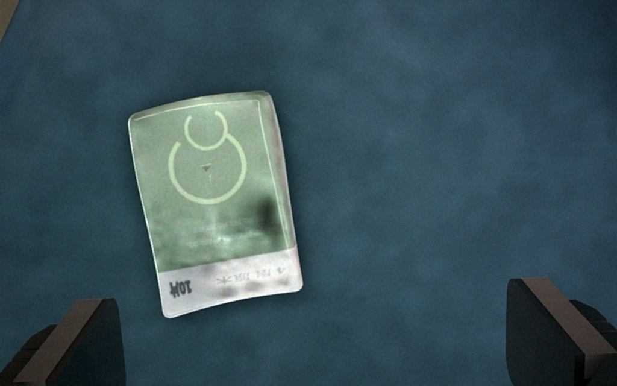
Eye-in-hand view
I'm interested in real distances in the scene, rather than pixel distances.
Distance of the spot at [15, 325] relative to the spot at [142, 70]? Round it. 0.11m
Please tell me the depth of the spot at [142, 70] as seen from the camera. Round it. 0.28m
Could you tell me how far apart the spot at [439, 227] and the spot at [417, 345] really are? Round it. 0.05m
